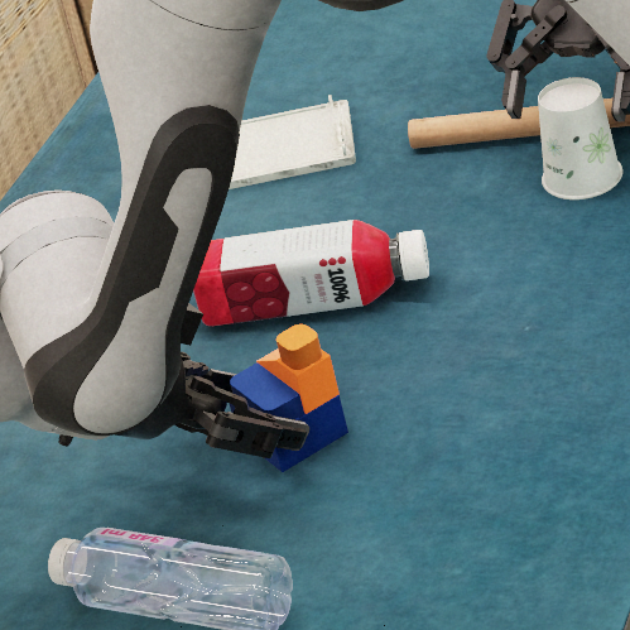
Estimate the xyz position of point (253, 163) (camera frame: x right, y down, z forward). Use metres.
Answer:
(-0.056, -0.138, 2.237)

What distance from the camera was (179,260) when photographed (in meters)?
1.563

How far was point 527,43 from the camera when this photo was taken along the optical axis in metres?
2.092

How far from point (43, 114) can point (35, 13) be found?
11.9 cm

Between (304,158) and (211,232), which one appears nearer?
(211,232)

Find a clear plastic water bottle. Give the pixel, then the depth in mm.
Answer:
(129, 582), 1755 mm

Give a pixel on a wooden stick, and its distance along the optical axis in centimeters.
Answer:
(495,128), 218.6 centimeters

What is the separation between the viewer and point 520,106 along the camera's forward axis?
2101 millimetres

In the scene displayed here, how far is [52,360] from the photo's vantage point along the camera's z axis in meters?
1.590

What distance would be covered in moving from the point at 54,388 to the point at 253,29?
0.886 feet

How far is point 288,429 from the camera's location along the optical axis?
1842 millimetres

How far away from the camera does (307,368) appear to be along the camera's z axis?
6.100 ft

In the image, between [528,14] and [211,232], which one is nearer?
[211,232]

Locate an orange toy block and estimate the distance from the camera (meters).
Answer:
(293, 360), 1.855 meters

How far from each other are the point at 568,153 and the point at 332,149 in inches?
9.75

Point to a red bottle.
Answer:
(332, 272)

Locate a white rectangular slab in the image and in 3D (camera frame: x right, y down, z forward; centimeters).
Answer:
[280, 135], at (-3.1, -16.5, 226.6)

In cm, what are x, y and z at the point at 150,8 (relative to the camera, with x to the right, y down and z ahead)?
(-10.0, -18.6, 149.1)

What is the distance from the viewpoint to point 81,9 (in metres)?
2.892

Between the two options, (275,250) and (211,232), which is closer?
(211,232)

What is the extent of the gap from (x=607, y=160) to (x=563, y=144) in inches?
1.75

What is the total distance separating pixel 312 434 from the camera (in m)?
1.889
